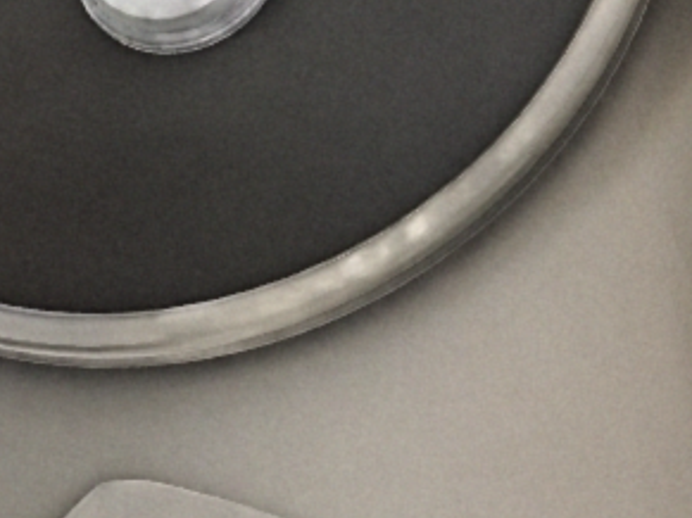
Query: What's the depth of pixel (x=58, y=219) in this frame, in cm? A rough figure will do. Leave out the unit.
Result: 61
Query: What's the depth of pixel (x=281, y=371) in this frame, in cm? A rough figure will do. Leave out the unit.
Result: 60
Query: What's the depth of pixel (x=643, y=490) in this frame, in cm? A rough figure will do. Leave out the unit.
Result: 56
